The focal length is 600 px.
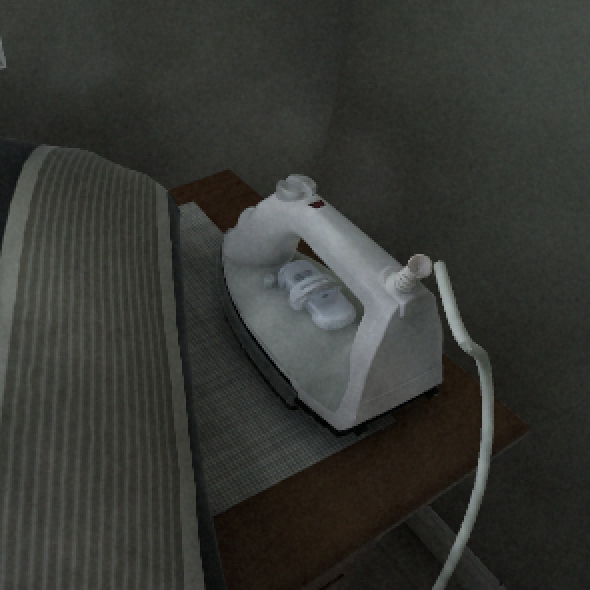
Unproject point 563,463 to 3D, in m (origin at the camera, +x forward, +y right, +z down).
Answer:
(0.810, 0.332, 0.221)

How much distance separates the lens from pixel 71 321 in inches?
11.33

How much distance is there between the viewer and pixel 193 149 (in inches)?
30.68

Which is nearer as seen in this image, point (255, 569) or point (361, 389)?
point (255, 569)

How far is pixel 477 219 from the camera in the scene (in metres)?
0.80

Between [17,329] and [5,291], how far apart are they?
0.03 metres

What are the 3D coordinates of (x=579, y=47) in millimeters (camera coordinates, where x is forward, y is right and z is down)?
(649, 254, -223)

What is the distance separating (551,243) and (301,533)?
0.47 meters

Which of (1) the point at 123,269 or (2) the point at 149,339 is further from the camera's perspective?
(1) the point at 123,269

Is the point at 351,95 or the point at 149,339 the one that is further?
the point at 351,95

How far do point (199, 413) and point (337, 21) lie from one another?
1.901 feet

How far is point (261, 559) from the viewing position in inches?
15.27

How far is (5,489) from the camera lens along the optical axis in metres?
0.22

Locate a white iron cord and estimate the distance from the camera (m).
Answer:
[487,399], 0.353 m

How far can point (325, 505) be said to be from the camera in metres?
0.43

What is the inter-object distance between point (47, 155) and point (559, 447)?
2.304ft

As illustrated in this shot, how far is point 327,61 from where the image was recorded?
0.86m

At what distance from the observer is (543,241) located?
73.7 cm
